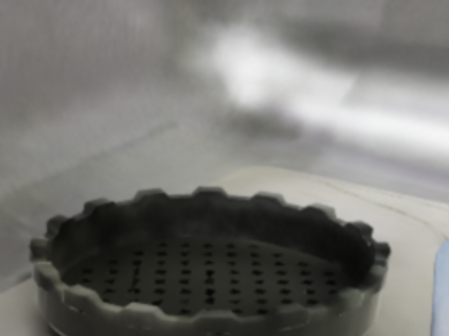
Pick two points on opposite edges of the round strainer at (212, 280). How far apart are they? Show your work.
Real size: about 7.0 cm
Edges: (33, 280), (388, 280)
Apparent size = 388 - 33 = 355 px
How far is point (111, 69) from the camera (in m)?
0.370
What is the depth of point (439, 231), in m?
0.345
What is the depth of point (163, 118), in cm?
38.2
